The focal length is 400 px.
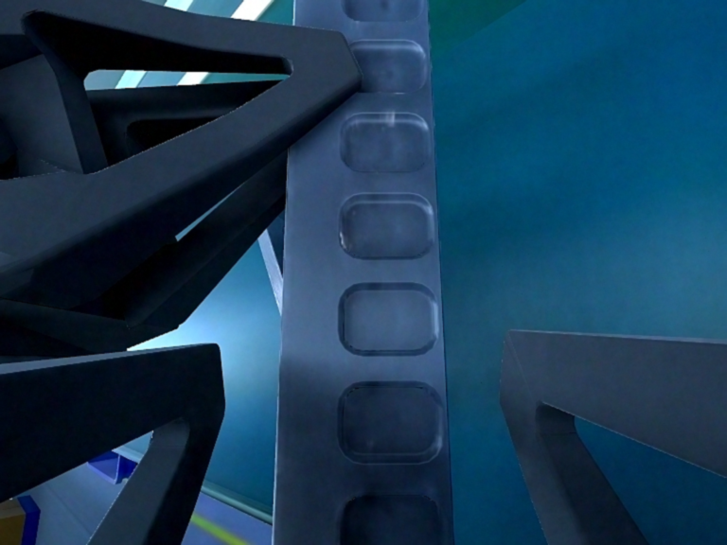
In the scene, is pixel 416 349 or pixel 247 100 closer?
pixel 416 349

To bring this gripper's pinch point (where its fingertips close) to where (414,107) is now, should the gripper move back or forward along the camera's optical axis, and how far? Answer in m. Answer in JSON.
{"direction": "forward", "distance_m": 0.019}

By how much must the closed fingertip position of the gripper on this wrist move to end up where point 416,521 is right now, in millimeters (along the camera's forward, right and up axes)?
(2, 11, -29)

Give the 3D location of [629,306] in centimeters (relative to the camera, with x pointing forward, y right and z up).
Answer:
(12.8, 8.5, -1.1)

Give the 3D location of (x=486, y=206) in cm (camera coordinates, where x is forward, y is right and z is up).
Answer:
(17.0, 5.2, 2.8)

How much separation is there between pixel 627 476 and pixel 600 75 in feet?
0.45

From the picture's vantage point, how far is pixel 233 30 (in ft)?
0.29

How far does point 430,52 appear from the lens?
0.10 metres

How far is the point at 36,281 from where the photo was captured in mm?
64

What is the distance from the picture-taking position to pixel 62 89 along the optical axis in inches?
3.08

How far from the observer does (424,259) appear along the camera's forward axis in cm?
8.4

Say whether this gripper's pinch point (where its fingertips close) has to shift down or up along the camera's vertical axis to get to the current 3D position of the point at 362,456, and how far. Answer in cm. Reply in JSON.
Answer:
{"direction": "down", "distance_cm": 1.7}

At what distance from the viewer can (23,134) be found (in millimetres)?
75

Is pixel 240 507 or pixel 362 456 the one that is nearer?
pixel 362 456

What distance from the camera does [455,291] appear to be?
0.17 metres

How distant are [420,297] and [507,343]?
0.02m

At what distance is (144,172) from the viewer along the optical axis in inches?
2.81

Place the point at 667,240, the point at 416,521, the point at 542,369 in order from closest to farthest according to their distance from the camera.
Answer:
1. the point at 542,369
2. the point at 416,521
3. the point at 667,240

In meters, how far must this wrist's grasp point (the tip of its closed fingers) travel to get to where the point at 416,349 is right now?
0.01

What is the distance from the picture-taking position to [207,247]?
97 millimetres

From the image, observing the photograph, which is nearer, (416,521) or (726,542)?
(416,521)

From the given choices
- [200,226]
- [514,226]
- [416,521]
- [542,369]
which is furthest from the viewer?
[514,226]

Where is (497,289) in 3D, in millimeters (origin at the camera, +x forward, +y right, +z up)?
(160, 54, -7)

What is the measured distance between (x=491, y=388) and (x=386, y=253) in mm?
95

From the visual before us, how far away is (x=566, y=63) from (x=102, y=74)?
1127 millimetres

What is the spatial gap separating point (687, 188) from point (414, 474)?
11.9 centimetres

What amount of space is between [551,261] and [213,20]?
0.13 meters
